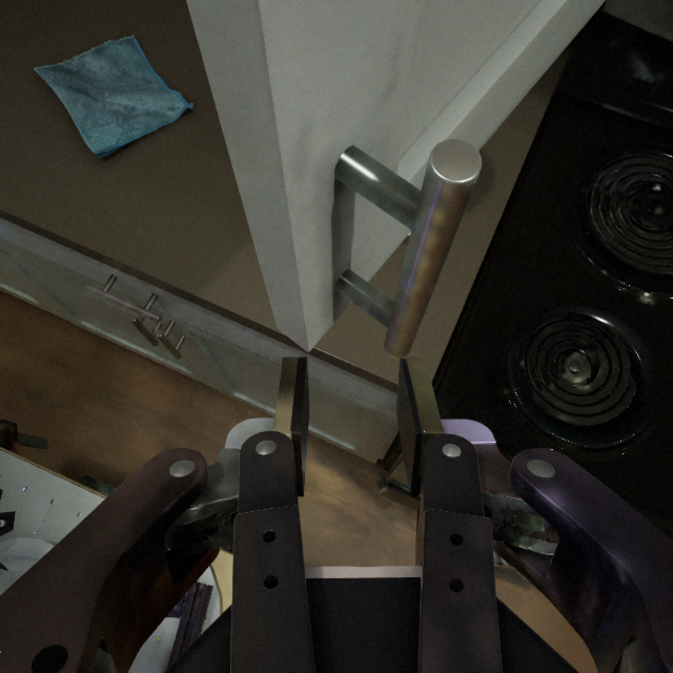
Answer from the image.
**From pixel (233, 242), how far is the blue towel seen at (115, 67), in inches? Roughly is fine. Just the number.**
14

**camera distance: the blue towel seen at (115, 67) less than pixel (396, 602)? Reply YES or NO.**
NO

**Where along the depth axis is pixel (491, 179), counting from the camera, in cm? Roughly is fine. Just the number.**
81

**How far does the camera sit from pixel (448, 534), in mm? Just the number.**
104

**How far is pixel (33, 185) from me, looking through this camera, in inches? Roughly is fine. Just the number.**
32

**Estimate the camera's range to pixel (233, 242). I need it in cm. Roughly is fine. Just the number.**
78

